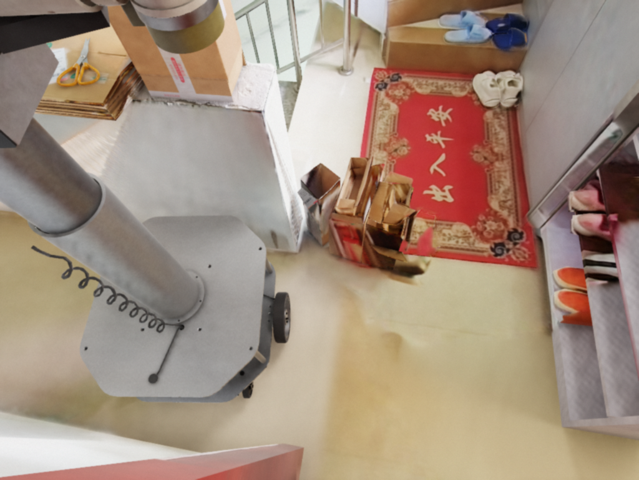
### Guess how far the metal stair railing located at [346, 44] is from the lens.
2.12 m

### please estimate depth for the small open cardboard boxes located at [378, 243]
1.49 m

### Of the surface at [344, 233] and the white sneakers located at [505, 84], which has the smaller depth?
The surface at [344, 233]

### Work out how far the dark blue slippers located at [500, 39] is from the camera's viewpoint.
2.04 m

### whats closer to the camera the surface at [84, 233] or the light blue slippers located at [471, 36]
The surface at [84, 233]

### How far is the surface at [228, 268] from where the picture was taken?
1.31 m

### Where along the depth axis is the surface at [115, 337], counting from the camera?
1.22 m

